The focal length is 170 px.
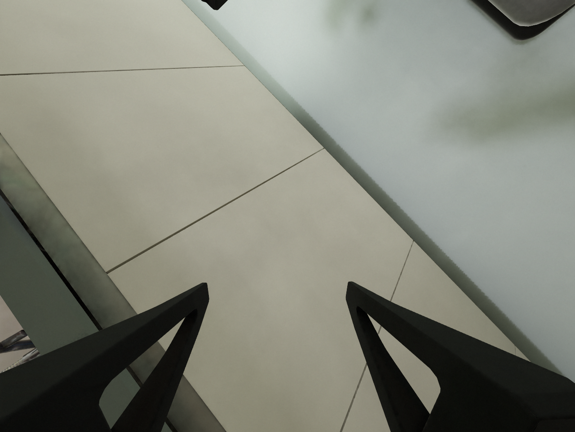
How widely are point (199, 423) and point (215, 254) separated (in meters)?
0.258

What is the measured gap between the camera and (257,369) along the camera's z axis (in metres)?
0.305

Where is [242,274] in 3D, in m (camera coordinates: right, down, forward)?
(-0.098, 0.127, 0.363)

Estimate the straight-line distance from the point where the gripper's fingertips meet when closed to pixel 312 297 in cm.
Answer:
33.2

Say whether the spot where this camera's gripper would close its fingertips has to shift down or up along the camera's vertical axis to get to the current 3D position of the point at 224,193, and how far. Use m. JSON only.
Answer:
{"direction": "up", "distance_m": 0.105}

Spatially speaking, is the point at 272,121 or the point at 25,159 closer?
the point at 25,159

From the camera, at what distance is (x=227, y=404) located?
0.272 metres

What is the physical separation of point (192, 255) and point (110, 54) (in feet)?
2.110

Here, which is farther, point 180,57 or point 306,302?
point 180,57

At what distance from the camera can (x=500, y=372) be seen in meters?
0.039

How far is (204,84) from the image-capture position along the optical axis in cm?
57.2

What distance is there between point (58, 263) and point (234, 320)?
0.302 m

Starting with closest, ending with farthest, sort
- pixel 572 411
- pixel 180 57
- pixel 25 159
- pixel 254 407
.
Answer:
1. pixel 572 411
2. pixel 254 407
3. pixel 25 159
4. pixel 180 57

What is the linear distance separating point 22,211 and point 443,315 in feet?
3.368

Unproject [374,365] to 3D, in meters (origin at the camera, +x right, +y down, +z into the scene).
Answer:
(0.041, 0.071, 0.079)

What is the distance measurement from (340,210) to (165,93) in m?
0.643

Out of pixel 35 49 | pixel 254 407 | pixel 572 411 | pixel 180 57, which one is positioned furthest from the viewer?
pixel 180 57

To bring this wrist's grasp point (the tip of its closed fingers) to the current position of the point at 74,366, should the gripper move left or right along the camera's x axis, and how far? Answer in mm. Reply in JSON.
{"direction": "left", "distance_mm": 46}

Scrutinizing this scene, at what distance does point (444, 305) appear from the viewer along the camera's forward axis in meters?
0.548

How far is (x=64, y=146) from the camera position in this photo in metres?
0.341

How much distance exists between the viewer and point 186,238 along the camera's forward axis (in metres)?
0.353

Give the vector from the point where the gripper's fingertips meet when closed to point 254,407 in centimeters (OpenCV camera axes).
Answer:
(-5.0, 27.6, 17.5)

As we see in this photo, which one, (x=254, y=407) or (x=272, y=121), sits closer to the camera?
(x=254, y=407)

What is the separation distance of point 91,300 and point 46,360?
35.3cm

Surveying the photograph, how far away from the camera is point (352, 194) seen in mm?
616

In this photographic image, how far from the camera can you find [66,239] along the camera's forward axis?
28.6 centimetres

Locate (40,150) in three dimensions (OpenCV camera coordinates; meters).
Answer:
(-0.480, -0.127, 0.323)
